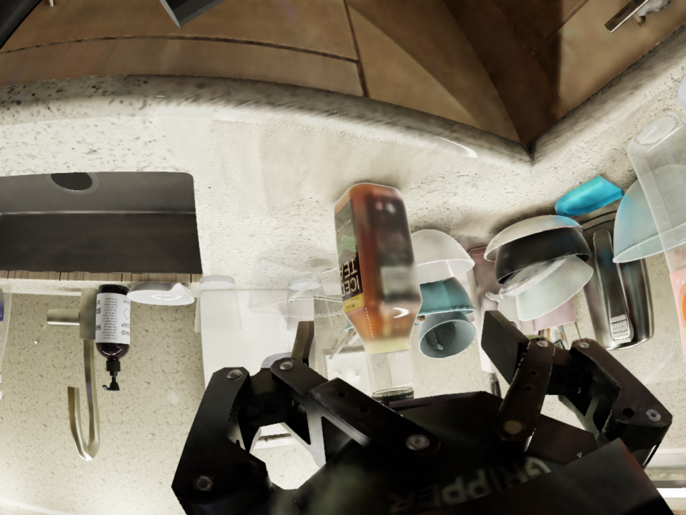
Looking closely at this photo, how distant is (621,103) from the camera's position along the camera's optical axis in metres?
0.203

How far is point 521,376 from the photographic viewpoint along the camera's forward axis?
8.7 cm

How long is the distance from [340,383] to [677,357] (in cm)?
89.9

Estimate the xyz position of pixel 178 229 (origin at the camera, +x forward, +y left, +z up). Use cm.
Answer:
(62.0, 33.8, 5.7)

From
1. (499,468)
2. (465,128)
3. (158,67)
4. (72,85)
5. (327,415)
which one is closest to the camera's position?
(499,468)

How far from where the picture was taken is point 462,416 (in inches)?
3.27

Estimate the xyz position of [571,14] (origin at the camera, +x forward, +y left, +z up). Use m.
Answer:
(0.253, -0.274, 0.292)

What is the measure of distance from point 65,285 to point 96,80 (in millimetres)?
577

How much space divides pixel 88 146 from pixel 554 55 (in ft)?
1.606

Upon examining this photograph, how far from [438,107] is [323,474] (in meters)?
0.340

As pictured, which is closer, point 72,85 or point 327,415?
point 327,415

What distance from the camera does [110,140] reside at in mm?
195

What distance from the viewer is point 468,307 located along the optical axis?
530mm

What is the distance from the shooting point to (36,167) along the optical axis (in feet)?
0.630

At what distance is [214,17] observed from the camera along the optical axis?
0.816 feet

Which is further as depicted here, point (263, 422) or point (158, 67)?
point (158, 67)

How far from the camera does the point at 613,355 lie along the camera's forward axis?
25.41 inches
